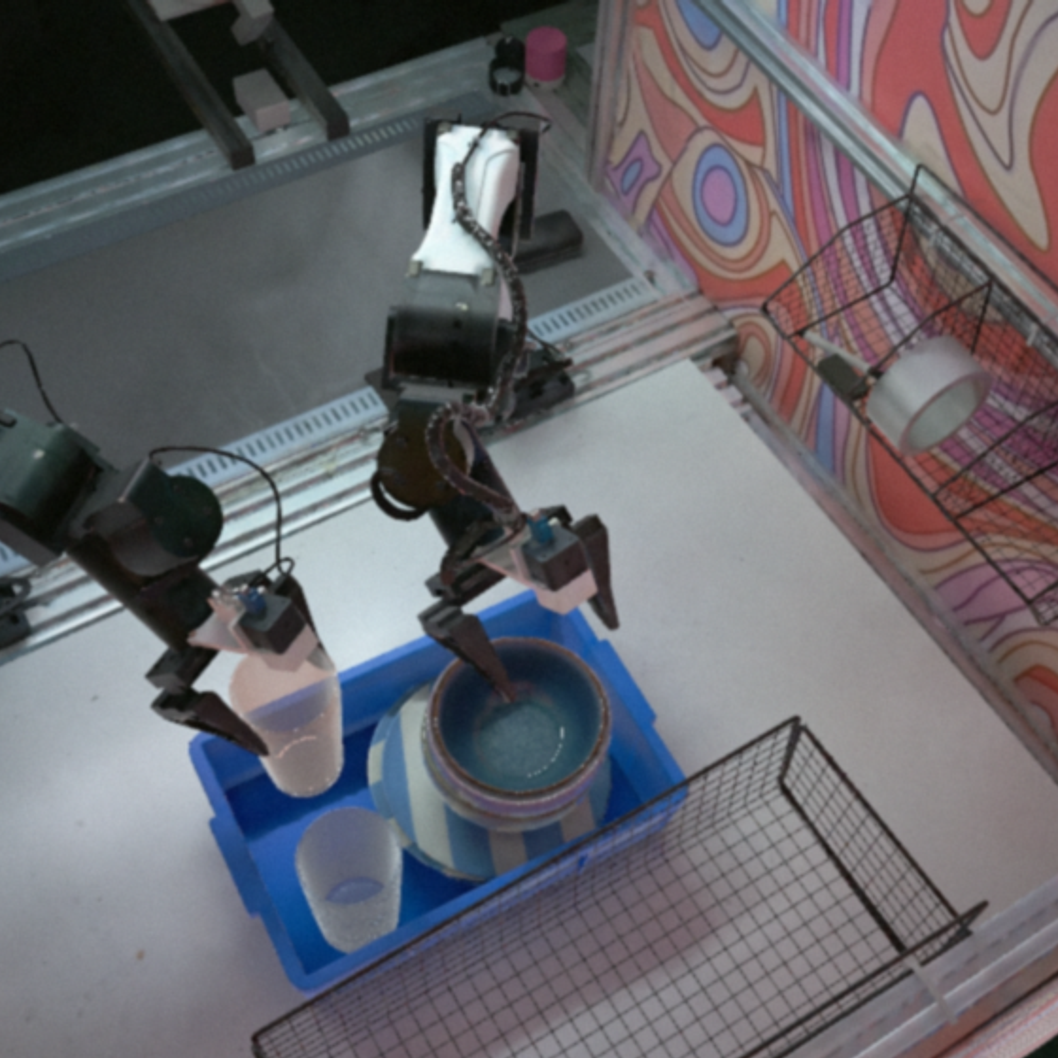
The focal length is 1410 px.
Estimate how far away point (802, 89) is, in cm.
127.6
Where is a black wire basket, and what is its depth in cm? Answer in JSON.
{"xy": [909, 960], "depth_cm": 75.0}
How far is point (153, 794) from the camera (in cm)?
125.6
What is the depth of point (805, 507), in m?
1.478
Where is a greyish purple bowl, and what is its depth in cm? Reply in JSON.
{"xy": [492, 802], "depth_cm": 111.7}
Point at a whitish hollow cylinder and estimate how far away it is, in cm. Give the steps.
Pixel: (917, 426)
Edges: (886, 437), (970, 353)
Size in the image = √((970 - 886)² + (437 - 353)²) = 119 px
Actual size ≈ 9.5 cm
Depth = focal length · actual size / size in the image = 1410 · 9.5 / 119 = 112.6 cm
